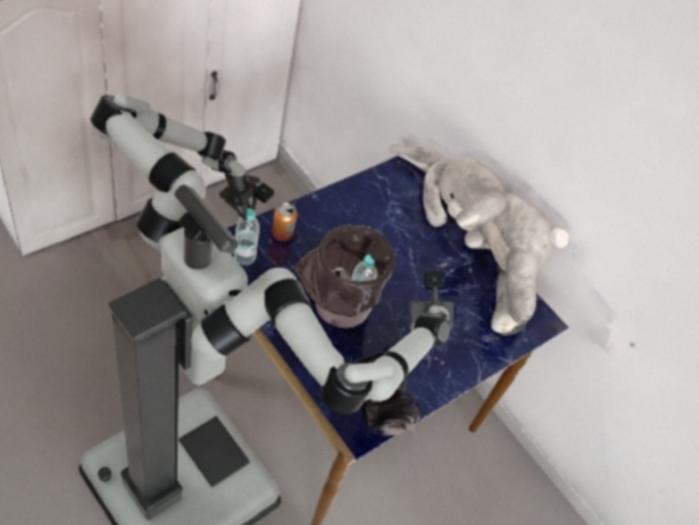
For this image, determine the depth of the spot at (425, 362). Give it in m.
2.32
Give me the direct distance from the orange can at (286, 214) to the grey plush rabbit toy at (506, 219). Give it in m.
0.65
I'm trying to figure out if the grey plush rabbit toy at (506, 219) or the spot at (192, 36) is closer to the camera. Which?
grey plush rabbit toy at (506, 219)
